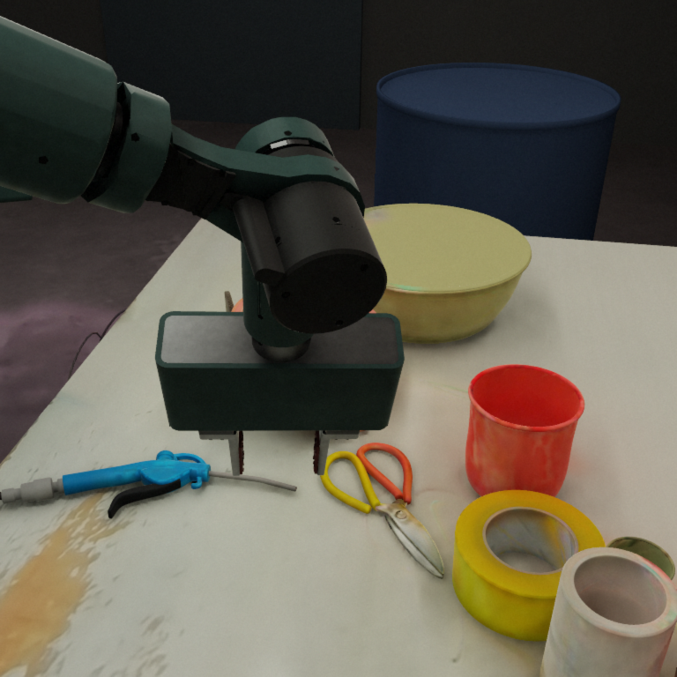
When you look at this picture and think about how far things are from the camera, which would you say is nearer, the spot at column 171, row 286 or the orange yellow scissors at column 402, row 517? The orange yellow scissors at column 402, row 517 is in front.
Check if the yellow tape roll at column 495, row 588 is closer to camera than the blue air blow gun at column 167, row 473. Yes
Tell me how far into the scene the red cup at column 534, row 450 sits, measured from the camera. About 31.6 inches from the camera.
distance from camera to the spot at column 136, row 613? About 28.8 inches.
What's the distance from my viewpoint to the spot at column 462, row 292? Around 41.4 inches.
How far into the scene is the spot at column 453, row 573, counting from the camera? That's 29.9 inches.
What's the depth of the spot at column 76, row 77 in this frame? Its depth is about 11.6 inches.
